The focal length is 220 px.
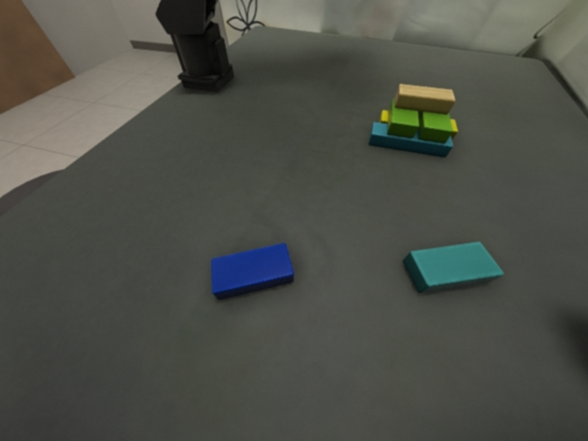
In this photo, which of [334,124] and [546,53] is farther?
[546,53]

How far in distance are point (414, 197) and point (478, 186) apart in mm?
70

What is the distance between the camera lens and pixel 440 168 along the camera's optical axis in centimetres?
24.1

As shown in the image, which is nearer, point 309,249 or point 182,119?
point 309,249

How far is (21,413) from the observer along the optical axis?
0.393ft

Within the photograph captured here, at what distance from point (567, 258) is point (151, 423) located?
0.306m

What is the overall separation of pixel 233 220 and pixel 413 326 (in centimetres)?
15.7

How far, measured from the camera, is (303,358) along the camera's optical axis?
0.454ft

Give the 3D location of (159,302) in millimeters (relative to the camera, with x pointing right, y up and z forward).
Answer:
(-96, -57, 155)

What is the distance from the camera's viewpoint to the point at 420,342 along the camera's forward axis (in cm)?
14.5

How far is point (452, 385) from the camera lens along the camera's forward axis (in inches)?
5.23

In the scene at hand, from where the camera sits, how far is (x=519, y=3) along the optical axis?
396 millimetres

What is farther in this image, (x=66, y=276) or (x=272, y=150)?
(x=272, y=150)

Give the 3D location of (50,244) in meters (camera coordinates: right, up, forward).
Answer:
(-0.204, -0.020, 0.180)

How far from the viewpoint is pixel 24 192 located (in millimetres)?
578

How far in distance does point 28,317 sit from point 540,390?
322 mm

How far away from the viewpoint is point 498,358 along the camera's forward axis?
141mm
